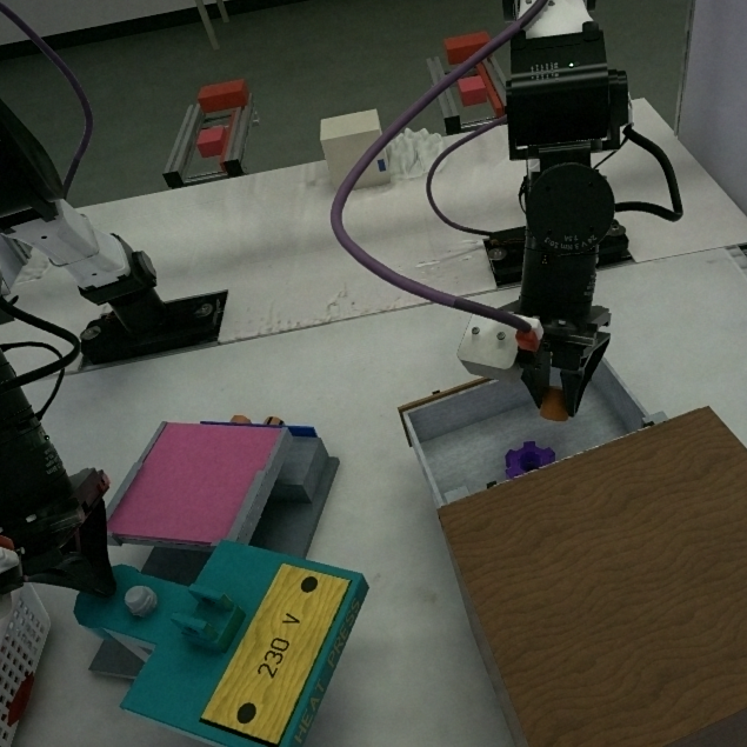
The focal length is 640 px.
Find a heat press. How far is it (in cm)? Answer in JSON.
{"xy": [155, 633], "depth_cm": 48.2}
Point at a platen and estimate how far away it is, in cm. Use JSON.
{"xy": [164, 504], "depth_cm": 60.1}
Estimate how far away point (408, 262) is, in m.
1.004
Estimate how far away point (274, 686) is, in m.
0.442
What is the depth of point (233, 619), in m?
0.466
